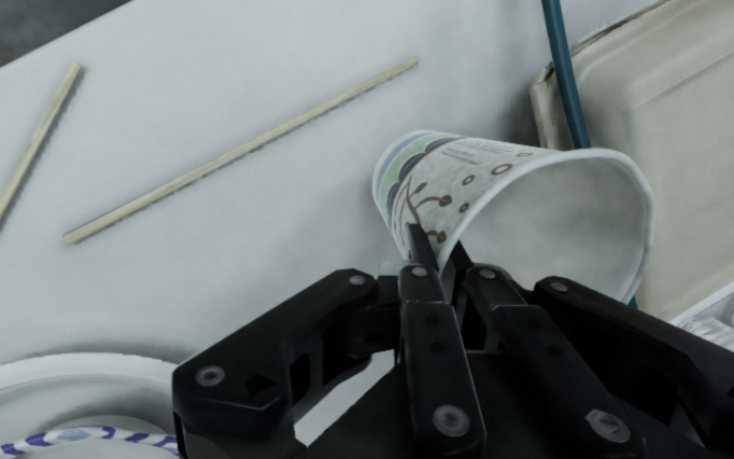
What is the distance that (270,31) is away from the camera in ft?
0.738

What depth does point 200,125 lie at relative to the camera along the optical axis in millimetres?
232

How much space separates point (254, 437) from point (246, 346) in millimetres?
18

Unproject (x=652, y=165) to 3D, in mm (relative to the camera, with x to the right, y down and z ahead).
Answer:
(167, -38, 255)

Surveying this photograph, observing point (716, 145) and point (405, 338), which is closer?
point (405, 338)

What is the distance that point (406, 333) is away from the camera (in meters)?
0.095

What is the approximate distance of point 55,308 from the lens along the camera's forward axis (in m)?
0.246

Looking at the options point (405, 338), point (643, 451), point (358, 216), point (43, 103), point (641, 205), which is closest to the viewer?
point (643, 451)

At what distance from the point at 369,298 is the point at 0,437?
11.38 inches

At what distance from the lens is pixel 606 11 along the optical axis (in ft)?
0.937

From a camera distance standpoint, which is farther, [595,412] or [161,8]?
[161,8]

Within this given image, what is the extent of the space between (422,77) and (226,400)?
22.9cm

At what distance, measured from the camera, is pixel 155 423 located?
29.7 centimetres

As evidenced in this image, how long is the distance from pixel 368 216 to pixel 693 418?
0.700 ft

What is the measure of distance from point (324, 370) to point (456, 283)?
48 mm

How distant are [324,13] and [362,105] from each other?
54 millimetres

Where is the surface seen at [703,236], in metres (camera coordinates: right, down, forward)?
(0.225, 0.005, 0.294)

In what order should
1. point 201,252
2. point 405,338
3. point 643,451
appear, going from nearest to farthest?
1. point 643,451
2. point 405,338
3. point 201,252

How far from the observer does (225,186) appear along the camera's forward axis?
25.0 cm

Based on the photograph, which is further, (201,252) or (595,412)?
(201,252)

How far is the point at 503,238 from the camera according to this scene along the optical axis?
230mm

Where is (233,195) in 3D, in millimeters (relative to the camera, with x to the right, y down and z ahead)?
(-79, -20, 253)

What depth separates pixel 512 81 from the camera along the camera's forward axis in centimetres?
28.4
